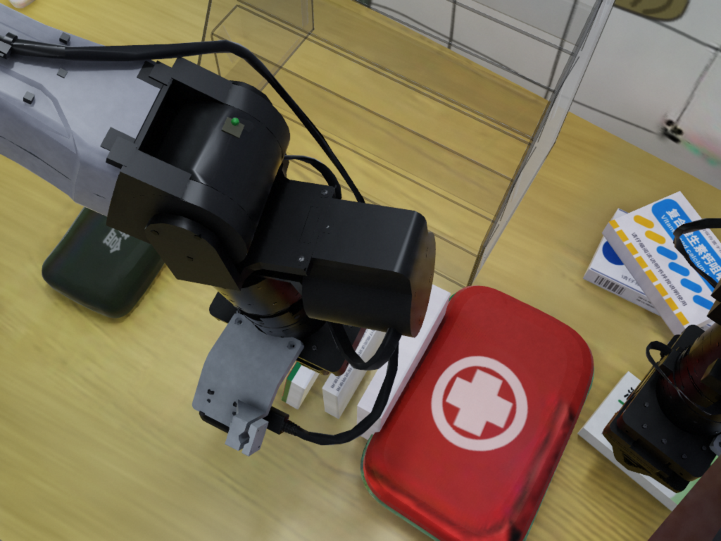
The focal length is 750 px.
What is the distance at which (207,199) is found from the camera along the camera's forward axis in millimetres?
319

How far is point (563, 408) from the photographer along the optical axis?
0.60 m

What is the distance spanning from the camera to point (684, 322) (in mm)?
645

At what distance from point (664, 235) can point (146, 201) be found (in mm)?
516

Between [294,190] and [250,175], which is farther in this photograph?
[294,190]

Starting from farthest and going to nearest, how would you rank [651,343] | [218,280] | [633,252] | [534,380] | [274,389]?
[633,252] → [534,380] → [651,343] → [274,389] → [218,280]

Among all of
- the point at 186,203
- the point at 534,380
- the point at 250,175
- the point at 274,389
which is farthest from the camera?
the point at 534,380

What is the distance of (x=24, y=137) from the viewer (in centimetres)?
31.6

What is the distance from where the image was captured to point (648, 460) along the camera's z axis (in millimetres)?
538

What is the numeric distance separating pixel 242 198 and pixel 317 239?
0.05 meters

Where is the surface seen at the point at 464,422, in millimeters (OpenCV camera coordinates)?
(82, 120, 592)

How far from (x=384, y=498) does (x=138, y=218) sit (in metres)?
0.33

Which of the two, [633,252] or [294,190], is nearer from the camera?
[294,190]

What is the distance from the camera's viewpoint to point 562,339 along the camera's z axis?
62.6 centimetres

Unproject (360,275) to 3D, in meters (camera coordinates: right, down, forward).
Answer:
(0.000, 0.003, 0.366)

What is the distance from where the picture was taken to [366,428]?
0.46 m

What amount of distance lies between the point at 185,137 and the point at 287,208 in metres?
0.07

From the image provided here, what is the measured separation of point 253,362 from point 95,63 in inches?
8.62

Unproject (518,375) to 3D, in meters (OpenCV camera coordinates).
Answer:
(0.129, 0.085, 0.610)

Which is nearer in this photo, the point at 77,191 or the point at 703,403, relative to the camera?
the point at 77,191

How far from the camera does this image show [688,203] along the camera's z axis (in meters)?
0.70

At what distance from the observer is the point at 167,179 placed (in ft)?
1.03

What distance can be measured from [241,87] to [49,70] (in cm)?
8.2
